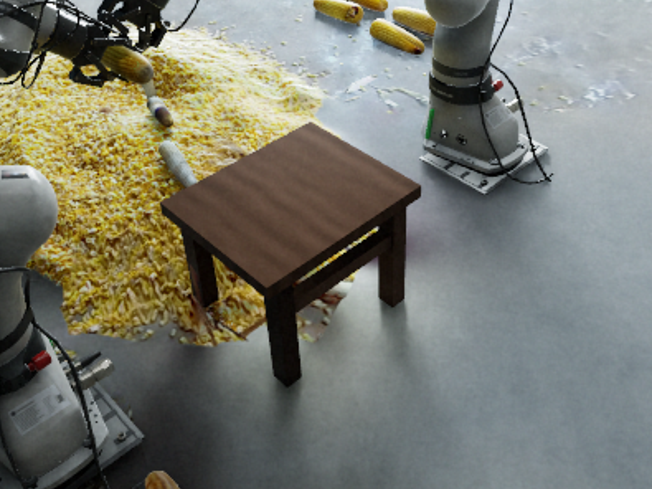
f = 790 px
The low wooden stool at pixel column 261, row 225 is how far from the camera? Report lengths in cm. about 110.6 cm
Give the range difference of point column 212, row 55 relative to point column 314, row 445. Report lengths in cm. about 73.7 cm
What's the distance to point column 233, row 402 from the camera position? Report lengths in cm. about 117.5 cm
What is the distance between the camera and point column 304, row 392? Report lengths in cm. about 118.2 cm
